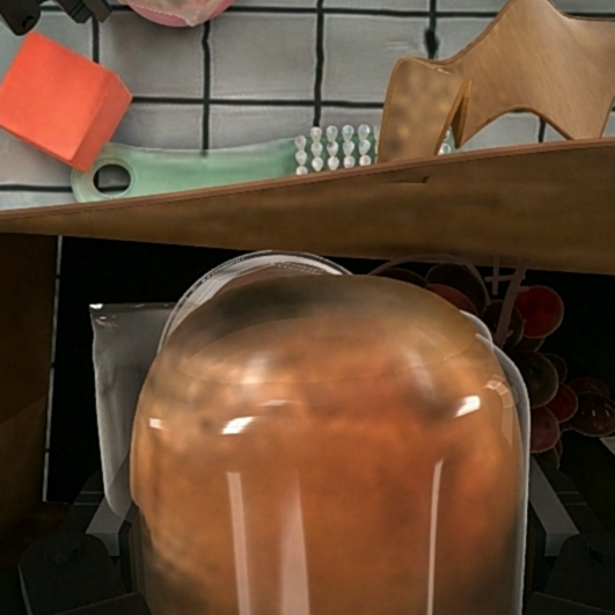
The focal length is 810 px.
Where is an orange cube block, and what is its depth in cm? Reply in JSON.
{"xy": [31, 95], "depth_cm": 31.3}
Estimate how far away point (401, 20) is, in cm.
34.5
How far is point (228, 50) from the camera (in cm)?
34.5
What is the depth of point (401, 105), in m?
0.093
